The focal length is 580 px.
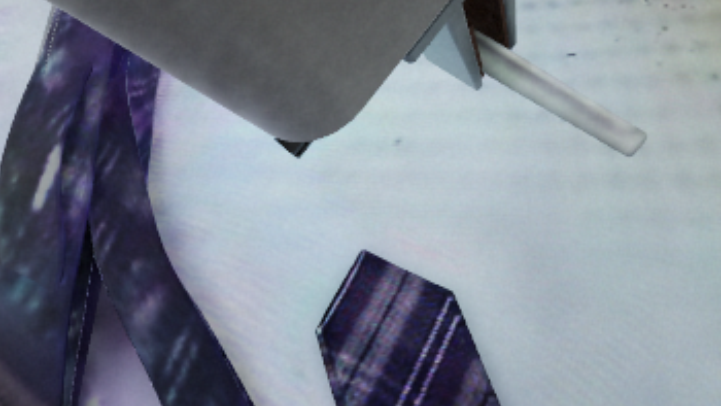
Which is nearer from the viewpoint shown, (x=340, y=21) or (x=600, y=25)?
(x=340, y=21)

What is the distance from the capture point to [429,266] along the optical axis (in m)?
0.329

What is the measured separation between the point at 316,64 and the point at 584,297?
24.2cm

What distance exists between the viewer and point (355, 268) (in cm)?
32.9

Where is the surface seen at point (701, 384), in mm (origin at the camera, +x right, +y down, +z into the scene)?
(146, 76, 287)

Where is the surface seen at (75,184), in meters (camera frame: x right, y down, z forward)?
(-0.174, -0.012, 0.328)

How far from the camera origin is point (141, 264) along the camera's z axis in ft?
1.010

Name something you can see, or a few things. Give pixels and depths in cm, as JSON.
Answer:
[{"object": "purple striped necktie", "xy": [429, 380], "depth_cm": 29.5}]

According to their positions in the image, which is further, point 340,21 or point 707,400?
point 707,400

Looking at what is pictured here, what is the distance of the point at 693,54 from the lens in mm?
383

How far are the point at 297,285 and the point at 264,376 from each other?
0.051 meters

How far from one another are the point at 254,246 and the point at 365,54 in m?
0.240

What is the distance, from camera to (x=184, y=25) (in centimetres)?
8.1

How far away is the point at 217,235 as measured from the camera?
0.355 m

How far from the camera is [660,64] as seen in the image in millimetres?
382

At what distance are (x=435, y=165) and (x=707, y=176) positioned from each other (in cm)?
14.3

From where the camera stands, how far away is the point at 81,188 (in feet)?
1.072
